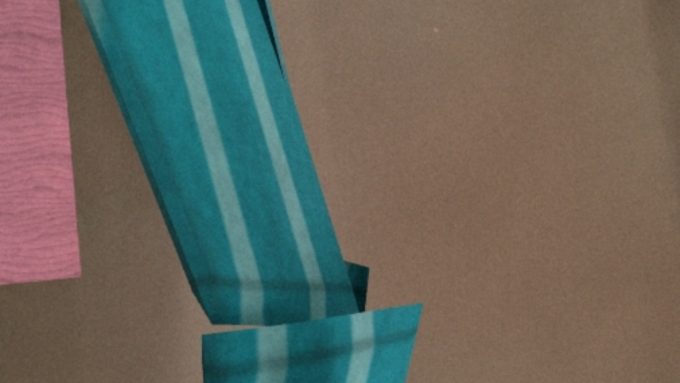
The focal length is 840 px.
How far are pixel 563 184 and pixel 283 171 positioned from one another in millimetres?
642

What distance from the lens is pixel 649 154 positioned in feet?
2.62

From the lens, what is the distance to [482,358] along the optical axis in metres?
0.76

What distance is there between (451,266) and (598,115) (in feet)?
0.66

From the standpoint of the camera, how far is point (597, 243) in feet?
2.58

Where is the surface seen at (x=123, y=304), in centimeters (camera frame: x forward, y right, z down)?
(66.5, -17.3, 9.0)

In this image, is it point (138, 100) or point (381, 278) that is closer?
point (138, 100)

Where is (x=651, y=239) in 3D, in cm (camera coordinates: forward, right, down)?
(80.3, 29.8, 4.6)

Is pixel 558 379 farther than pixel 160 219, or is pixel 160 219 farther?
pixel 558 379

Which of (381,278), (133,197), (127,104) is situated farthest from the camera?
(381,278)

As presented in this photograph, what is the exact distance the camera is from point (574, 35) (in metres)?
0.77

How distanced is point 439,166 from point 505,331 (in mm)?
164

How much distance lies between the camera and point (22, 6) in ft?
1.79

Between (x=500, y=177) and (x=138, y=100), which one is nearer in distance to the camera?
(x=138, y=100)

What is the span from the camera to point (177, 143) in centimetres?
13.7

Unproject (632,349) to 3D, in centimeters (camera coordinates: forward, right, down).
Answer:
(80.2, 28.0, 15.1)

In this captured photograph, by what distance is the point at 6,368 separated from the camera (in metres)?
0.64

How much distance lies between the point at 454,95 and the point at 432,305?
187 mm

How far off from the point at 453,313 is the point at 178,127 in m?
0.63

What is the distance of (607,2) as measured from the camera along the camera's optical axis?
776mm

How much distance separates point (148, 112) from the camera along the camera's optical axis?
0.13 m

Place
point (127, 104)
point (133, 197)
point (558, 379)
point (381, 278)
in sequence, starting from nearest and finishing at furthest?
point (127, 104), point (133, 197), point (381, 278), point (558, 379)

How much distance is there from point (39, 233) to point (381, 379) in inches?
17.53
